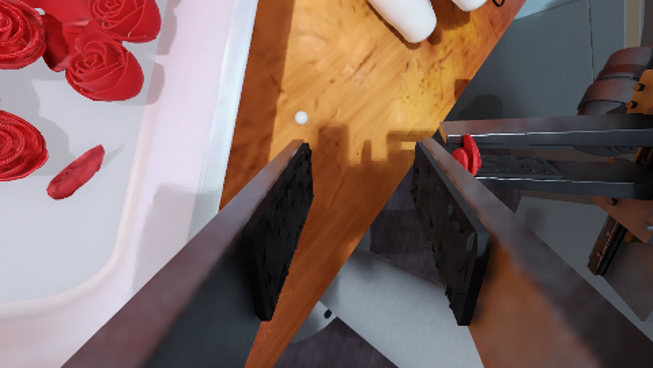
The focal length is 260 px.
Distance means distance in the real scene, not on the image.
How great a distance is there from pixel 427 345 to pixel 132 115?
437 millimetres

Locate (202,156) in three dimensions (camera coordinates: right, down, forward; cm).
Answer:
(-5.2, -1.3, 11.6)

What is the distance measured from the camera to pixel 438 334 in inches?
14.64

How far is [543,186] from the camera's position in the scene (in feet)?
0.357

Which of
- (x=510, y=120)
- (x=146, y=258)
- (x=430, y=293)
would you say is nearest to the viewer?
(x=510, y=120)

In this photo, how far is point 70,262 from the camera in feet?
0.494

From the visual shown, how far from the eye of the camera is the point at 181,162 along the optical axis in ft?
0.420

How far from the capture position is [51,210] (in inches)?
5.66

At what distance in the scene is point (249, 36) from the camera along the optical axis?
118 mm

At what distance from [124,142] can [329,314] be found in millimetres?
839

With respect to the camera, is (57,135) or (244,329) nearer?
(244,329)

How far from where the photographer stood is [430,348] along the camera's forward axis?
0.373 metres

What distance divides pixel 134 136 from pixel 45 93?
38mm

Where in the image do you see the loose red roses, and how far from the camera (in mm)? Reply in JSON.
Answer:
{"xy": [65, 37], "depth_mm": 133}

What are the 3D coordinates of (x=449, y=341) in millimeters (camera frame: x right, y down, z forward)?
(177, 216, 358)

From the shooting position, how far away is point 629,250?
12.5 centimetres

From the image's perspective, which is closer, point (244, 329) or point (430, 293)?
point (244, 329)
